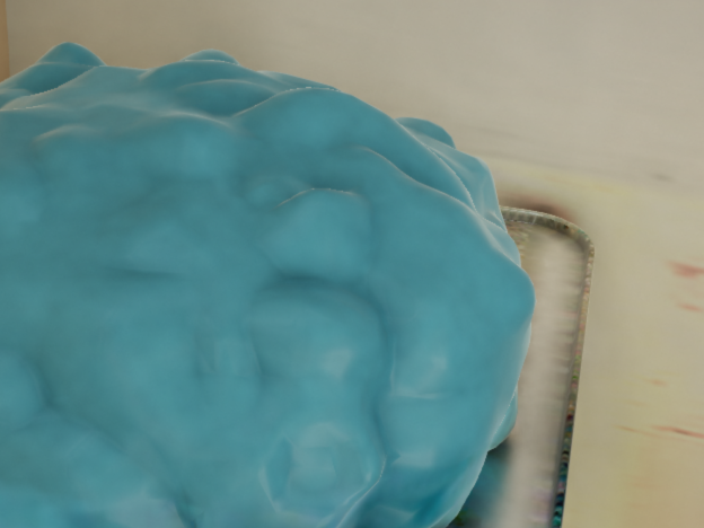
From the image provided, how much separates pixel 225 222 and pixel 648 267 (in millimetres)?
230

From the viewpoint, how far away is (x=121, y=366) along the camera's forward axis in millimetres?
238

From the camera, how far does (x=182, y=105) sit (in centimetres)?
29.8

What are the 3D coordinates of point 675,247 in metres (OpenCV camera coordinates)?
(0.117, -0.006, 0.438)

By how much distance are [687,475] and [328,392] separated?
0.909 feet

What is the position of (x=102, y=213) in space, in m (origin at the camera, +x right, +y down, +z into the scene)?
(-0.050, -0.010, 0.257)

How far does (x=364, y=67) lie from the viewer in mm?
451

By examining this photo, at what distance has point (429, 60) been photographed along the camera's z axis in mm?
441

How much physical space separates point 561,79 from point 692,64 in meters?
0.05

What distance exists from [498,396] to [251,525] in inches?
2.47

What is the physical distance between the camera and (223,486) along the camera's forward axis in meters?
0.24

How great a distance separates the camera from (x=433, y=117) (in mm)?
450

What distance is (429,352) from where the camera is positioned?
25.6 centimetres

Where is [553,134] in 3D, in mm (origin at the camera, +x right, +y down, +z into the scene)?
(72, -46, 436)

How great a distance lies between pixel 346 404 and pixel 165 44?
26.7cm

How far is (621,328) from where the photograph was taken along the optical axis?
0.46m

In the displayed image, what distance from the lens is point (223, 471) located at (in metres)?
0.24
